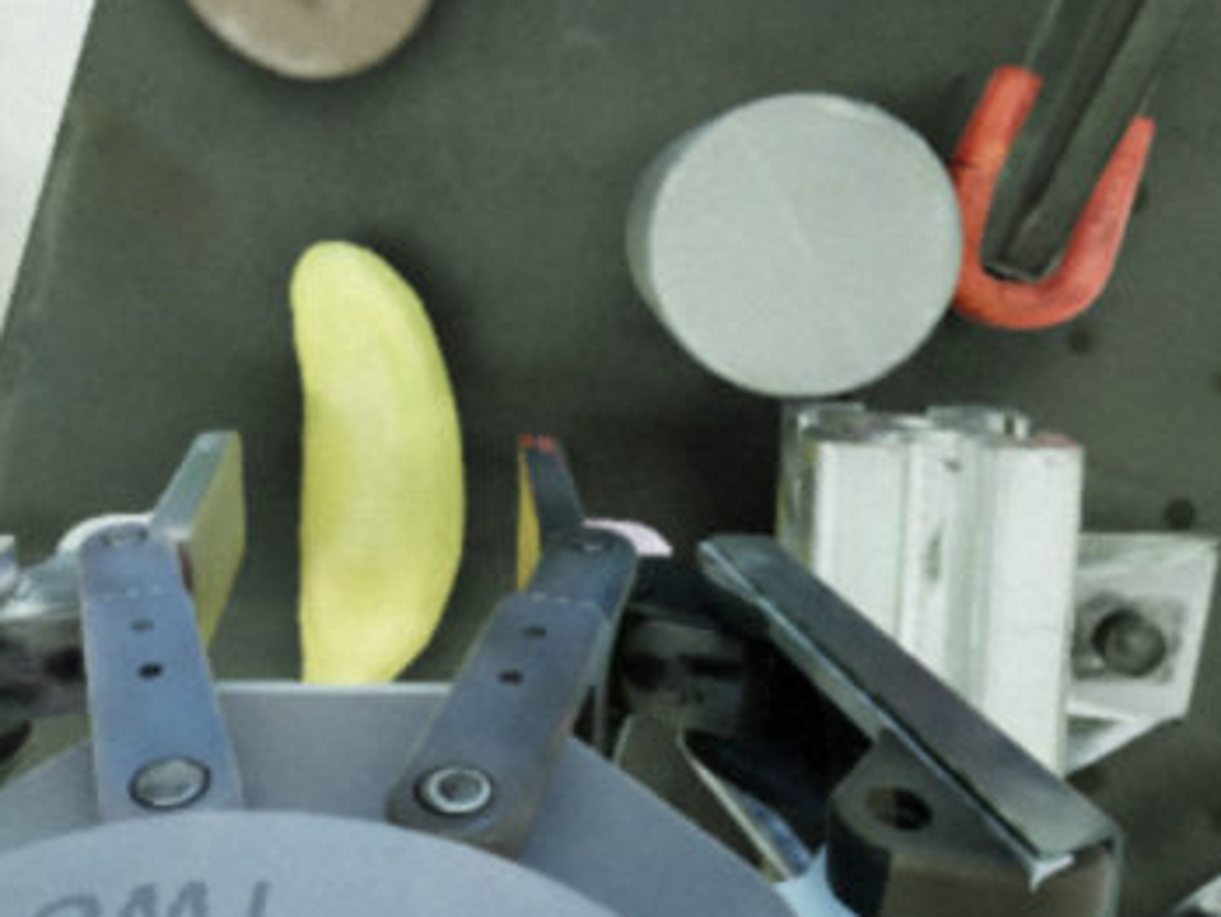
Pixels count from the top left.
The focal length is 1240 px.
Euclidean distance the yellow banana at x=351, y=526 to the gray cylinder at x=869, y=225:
0.103 m.
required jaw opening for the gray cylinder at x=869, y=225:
0.044 m.
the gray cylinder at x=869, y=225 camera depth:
0.173 m.
